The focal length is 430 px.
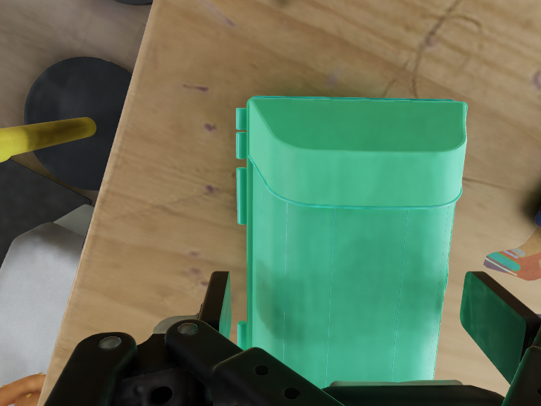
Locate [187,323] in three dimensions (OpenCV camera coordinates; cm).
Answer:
(-2.1, 3.1, 11.1)

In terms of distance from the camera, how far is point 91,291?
0.788 feet

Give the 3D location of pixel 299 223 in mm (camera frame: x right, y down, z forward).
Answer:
(9, 6, 129)

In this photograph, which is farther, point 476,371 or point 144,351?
point 476,371

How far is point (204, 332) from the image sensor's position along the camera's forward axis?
108 millimetres

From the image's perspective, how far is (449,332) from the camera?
0.805 feet

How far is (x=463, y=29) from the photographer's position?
0.672ft

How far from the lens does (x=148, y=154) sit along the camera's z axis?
22.1 centimetres

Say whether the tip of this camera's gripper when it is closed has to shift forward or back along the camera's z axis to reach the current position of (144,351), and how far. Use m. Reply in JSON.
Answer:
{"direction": "back", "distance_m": 0.059}

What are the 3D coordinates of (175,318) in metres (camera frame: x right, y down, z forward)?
(-0.028, 0.034, 0.125)

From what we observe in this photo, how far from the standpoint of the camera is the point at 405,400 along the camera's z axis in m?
0.09

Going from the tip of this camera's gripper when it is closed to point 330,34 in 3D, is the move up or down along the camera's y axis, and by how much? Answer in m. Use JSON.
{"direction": "up", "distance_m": 0.112}

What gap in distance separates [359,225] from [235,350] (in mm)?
51

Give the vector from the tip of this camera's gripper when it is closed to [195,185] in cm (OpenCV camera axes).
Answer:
(-6.8, -4.0, 5.5)

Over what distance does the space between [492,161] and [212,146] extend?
0.15 meters

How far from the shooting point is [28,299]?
32.03 inches

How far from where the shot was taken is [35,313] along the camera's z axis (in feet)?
2.69

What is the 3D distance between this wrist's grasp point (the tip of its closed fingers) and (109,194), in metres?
0.13

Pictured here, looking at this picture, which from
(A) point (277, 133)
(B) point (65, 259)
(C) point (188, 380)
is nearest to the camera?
(C) point (188, 380)

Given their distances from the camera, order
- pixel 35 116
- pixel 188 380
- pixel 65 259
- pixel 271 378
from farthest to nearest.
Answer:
pixel 35 116, pixel 65 259, pixel 188 380, pixel 271 378

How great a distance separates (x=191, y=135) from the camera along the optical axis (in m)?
0.22

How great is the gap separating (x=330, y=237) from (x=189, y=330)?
1.91 inches

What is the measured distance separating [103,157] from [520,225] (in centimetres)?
106.4

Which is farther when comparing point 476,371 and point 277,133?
point 476,371

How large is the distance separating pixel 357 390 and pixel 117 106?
1.11 metres

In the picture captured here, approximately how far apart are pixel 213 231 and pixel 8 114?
1135 millimetres

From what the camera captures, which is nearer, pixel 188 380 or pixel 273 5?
pixel 188 380
